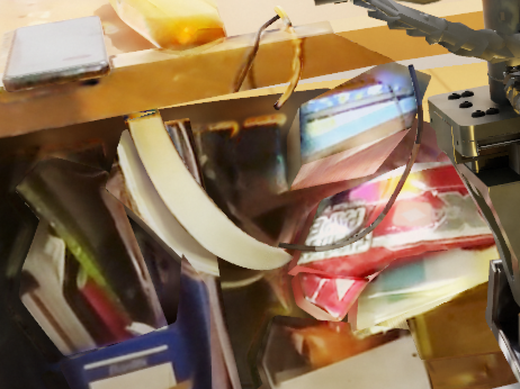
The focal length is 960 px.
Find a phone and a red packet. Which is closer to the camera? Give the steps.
Phone: pixel (37, 47), depth ≈ 76.0 cm
Red packet: pixel (324, 298), depth ≈ 91.6 cm
Compare the depths: 76.0 < 91.6
Closer to the camera: phone
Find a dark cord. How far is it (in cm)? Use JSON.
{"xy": [415, 153], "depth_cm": 79.8}
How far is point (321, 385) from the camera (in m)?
0.95
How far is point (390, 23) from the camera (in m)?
0.30
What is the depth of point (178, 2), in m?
0.74
